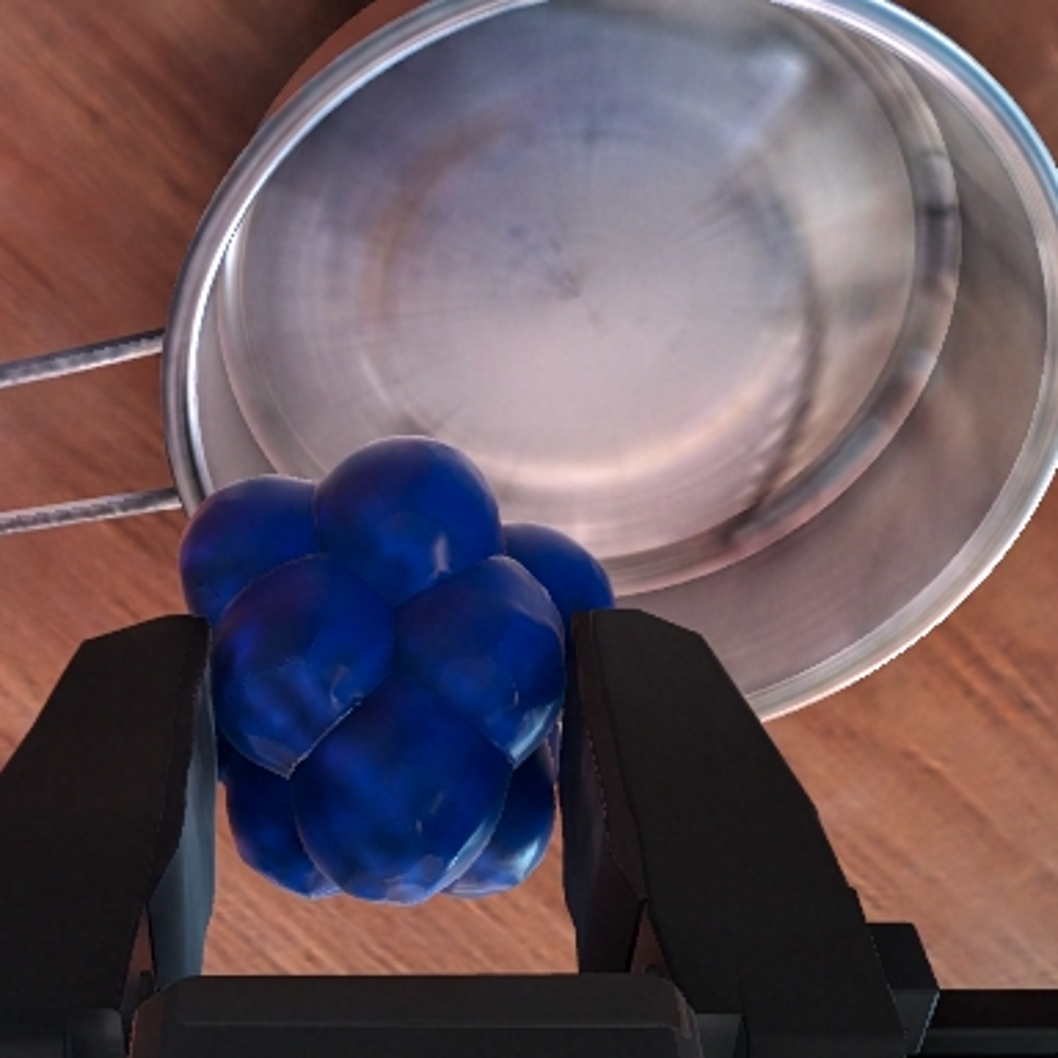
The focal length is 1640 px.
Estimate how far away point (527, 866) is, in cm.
15.6
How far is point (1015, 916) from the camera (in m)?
0.269
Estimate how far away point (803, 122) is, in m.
0.189
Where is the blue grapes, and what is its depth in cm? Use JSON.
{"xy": [442, 646], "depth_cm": 14.3}
